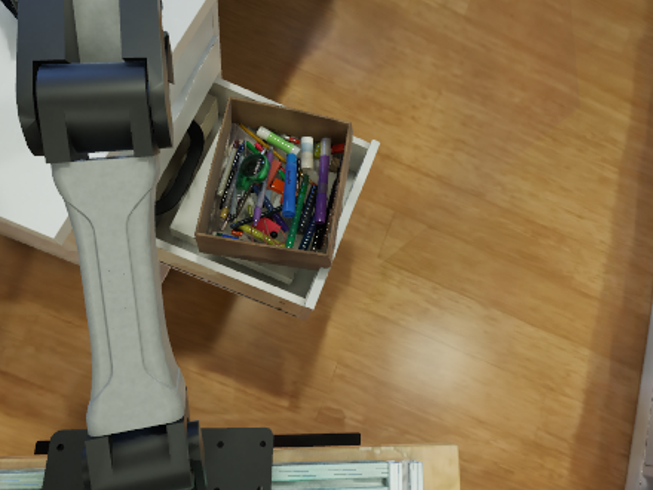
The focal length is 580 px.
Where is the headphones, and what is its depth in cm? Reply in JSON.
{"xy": [183, 178], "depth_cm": 99.7}
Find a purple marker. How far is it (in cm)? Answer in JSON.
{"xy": [321, 219], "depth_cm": 94.8}
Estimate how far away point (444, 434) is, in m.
1.371
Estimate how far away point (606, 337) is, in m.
1.548
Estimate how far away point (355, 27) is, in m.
1.688
